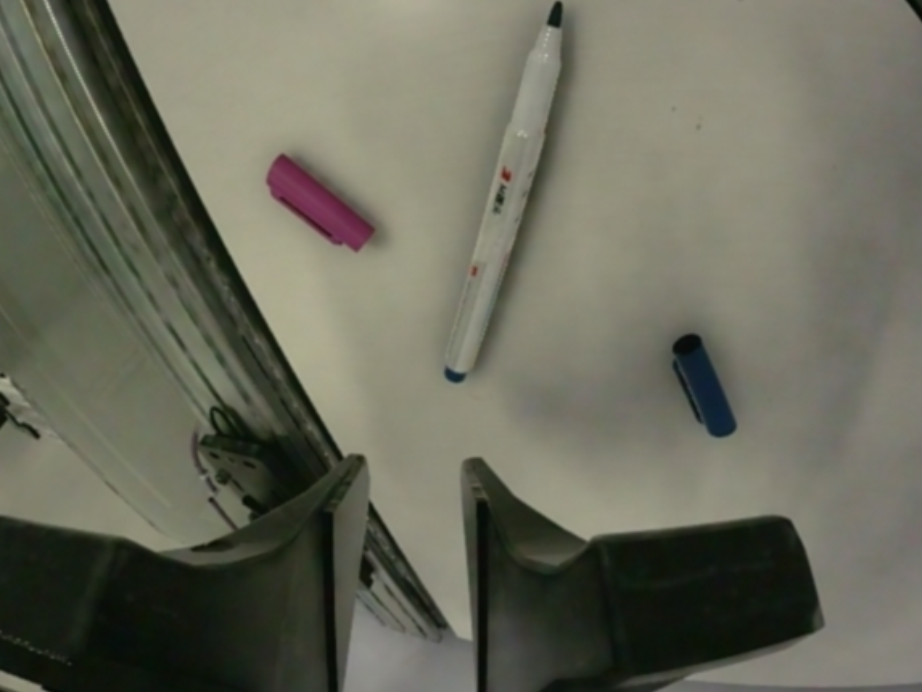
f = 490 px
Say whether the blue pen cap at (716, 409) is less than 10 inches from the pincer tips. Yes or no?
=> Yes
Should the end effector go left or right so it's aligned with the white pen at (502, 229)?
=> Right
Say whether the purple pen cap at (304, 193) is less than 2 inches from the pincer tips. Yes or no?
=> No
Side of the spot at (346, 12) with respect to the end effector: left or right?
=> Left
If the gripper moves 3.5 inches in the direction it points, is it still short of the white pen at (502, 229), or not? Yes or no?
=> No
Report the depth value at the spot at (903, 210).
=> 3.0 inches
